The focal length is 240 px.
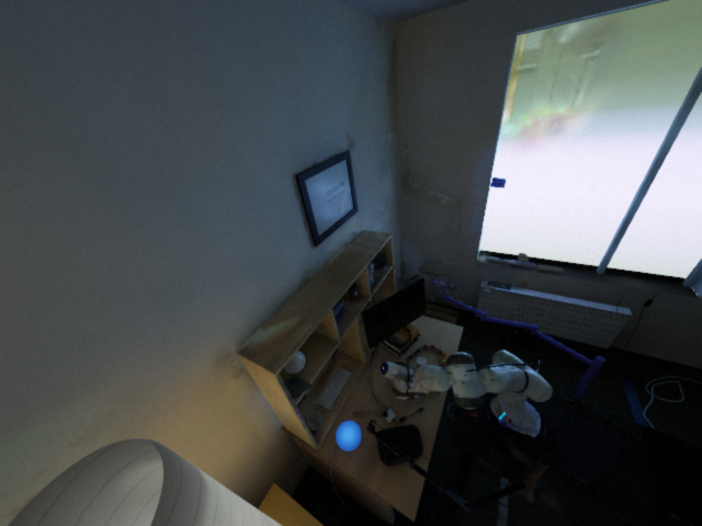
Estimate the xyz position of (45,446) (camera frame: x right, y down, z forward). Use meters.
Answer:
(-0.801, 0.482, 0.640)

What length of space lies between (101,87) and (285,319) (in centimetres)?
97.5

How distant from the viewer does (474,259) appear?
252.8cm

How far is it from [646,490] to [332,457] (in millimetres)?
1390

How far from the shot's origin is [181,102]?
761 mm

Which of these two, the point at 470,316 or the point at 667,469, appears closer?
the point at 667,469

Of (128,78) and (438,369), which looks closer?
(128,78)

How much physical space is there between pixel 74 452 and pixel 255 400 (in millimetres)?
665

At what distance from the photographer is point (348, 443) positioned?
1.314 metres

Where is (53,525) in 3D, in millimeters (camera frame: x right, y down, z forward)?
(-559, 494, 458)

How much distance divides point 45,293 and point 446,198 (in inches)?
98.58

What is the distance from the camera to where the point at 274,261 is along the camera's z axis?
1209mm

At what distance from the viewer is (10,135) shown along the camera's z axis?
0.513 metres

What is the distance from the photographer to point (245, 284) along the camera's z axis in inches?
42.65

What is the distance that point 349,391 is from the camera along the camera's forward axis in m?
1.603

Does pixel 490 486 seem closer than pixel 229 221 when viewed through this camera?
No

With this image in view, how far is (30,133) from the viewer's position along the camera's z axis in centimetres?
53.3
